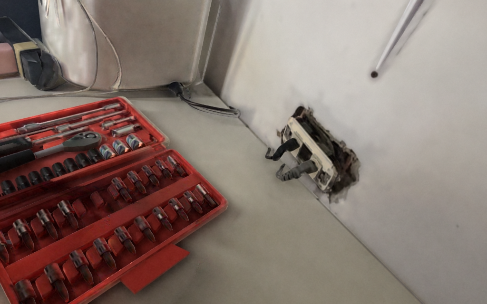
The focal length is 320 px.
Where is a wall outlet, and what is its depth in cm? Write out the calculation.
Location: (297, 129)
Endpoints: (287, 123), (334, 180)
Span in pixels = √((334 - 287)² + (180 - 123)²) = 74 px
Real span ≈ 11.9 cm
Distance = focal length × real span / span in pixels = 320 × 11.9 / 74 = 51.5 cm
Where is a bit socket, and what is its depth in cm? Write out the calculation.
Location: (77, 262)
Endpoints: (73, 250), (92, 284)
Span in pixels = √((92 - 73)² + (284 - 250)²) = 39 px
Real span ≈ 3.9 cm
Distance = focal length × real span / span in pixels = 320 × 3.9 / 39 = 32.0 cm
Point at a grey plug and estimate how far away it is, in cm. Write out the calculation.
Location: (302, 167)
Endpoints: (275, 174), (318, 165)
Span in pixels = √((318 - 275)² + (174 - 165)²) = 44 px
Real span ≈ 7.0 cm
Distance = focal length × real span / span in pixels = 320 × 7.0 / 44 = 50.9 cm
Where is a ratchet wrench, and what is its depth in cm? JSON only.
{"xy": [79, 144], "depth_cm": 41.5}
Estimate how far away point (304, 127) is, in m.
0.486
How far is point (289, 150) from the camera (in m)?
0.497
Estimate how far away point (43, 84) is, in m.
0.504
